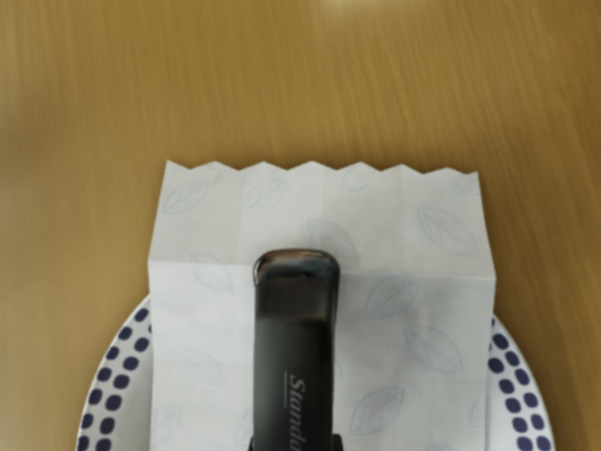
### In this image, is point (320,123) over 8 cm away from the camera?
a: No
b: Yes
b

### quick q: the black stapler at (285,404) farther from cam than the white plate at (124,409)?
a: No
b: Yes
a

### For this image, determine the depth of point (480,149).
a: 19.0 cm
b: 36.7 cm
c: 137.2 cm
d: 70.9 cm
a

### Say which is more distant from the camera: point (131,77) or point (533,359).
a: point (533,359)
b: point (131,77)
b

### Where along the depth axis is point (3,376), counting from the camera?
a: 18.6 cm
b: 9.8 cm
a

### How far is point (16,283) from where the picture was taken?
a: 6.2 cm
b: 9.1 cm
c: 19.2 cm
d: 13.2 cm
c

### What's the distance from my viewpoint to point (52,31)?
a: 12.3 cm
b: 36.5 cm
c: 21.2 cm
c

